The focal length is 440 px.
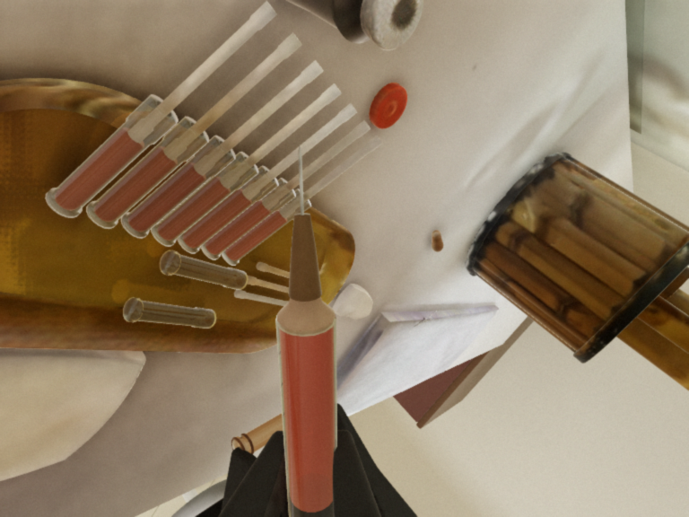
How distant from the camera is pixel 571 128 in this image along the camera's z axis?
0.408m

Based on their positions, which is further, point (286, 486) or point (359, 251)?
point (359, 251)

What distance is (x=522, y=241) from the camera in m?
0.395

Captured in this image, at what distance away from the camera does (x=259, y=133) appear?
167mm

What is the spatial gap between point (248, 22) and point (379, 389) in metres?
0.472

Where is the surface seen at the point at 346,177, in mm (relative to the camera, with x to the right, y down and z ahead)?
(1, -41, 222)

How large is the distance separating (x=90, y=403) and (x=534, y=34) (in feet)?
0.981

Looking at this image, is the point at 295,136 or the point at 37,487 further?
the point at 37,487

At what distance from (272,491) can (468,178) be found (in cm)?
29.0

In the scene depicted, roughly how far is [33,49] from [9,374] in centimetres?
10.8

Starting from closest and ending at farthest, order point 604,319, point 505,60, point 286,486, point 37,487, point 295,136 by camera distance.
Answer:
point 286,486 → point 295,136 → point 37,487 → point 505,60 → point 604,319

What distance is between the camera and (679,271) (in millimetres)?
334

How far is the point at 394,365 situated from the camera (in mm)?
492

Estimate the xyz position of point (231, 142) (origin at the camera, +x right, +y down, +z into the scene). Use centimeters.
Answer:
(-3.5, -3.6, 13.4)

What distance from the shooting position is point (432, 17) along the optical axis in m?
0.189

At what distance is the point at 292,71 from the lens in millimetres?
159

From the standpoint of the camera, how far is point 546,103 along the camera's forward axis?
0.332 meters
